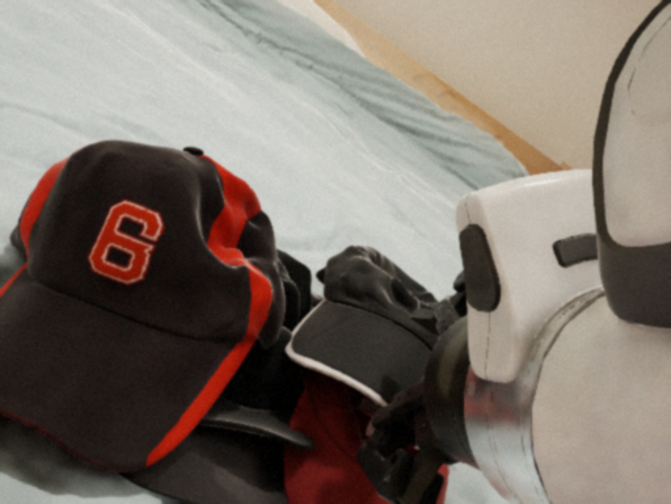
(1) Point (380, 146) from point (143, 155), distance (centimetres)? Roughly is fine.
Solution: The distance is about 122 centimetres.
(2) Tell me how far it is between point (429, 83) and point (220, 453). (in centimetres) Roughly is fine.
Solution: About 189 centimetres apart.
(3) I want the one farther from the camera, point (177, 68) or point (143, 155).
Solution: It's point (177, 68).
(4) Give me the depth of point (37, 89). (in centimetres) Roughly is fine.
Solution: It's 69 centimetres away.
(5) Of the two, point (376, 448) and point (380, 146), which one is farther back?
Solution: Looks like point (380, 146).
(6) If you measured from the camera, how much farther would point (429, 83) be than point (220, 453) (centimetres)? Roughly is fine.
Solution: 172 centimetres farther.
